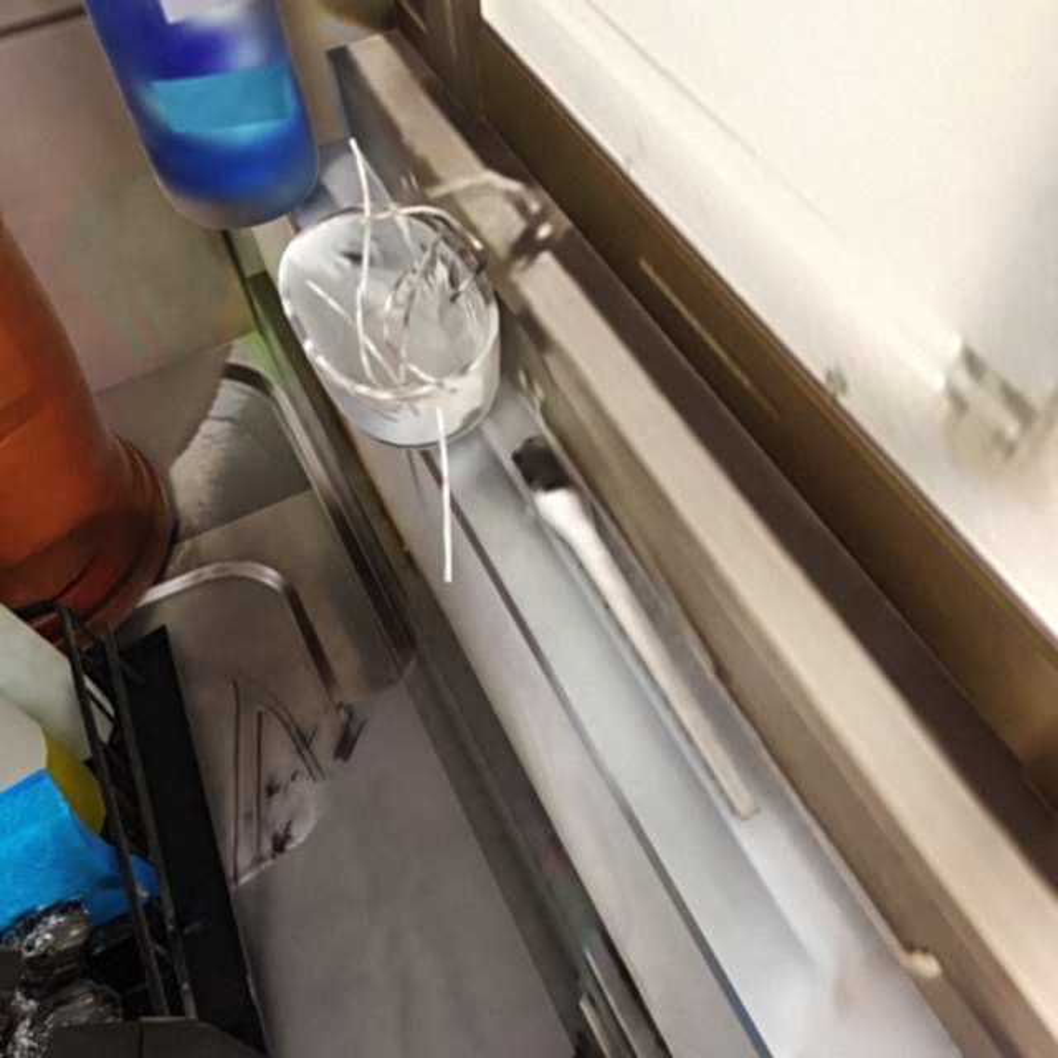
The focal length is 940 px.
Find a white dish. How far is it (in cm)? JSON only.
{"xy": [424, 301], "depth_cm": 34.3}
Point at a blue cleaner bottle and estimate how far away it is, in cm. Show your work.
Location: (232, 157)
Endpoints: (132, 123), (299, 77)
Span in pixels = √((299 - 132)² + (123 - 77)²) = 173 px
Physical span ≈ 6.4 cm
Distance = focal length × physical span / span in pixels = 940 × 6.4 / 173 = 34.8 cm
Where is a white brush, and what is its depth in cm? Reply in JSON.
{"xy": [571, 521], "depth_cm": 28.3}
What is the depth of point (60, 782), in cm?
39.4
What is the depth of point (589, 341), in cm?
28.5
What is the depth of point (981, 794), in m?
0.203
